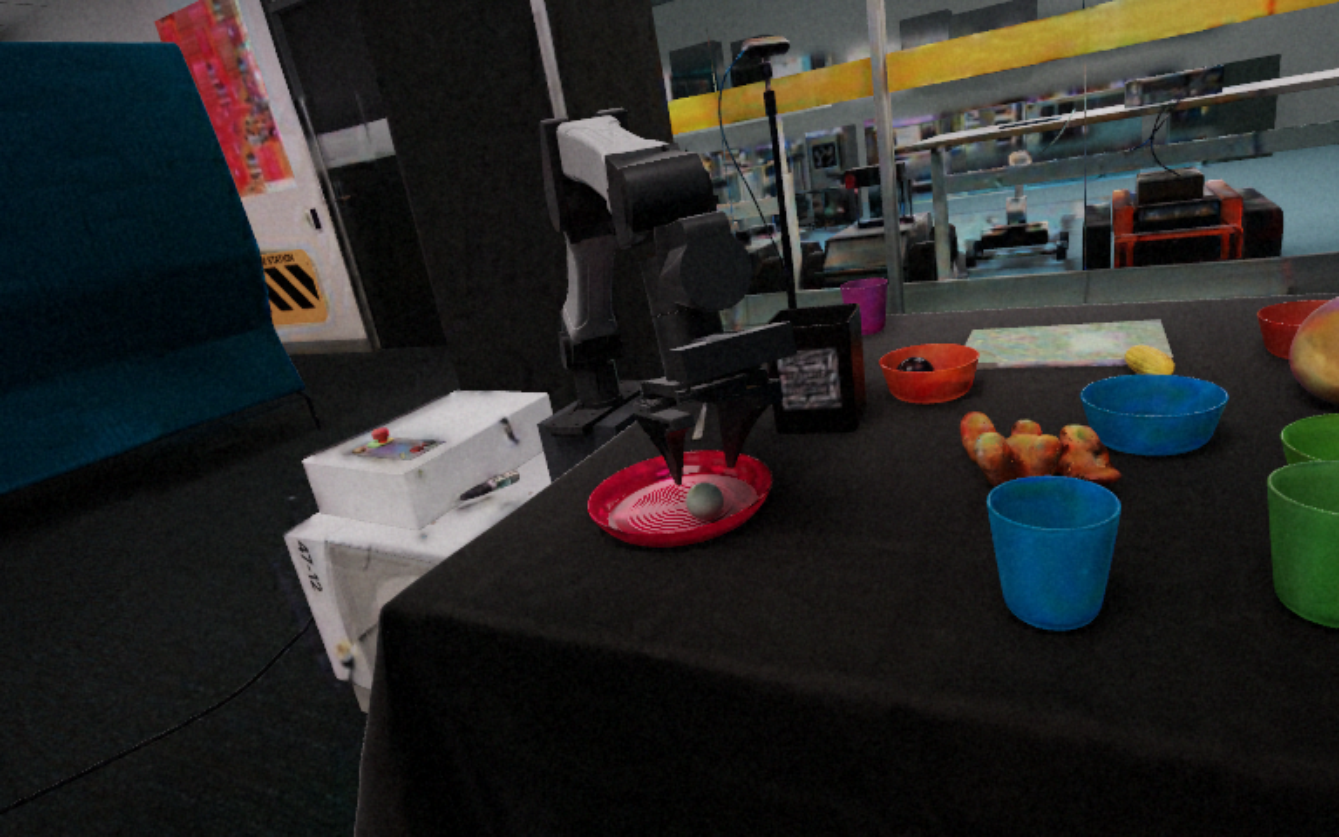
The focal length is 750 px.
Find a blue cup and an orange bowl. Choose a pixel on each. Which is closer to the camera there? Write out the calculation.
Blue cup: at (1071, 574), depth ≈ 45.9 cm
Orange bowl: at (914, 384), depth ≈ 88.9 cm
Compare the depths: 45.9 < 88.9
Answer: blue cup
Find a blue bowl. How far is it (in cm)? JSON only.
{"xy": [1181, 408], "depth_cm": 73.1}
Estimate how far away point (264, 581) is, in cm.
205.0
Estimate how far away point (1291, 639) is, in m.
0.447
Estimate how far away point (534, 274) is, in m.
2.154
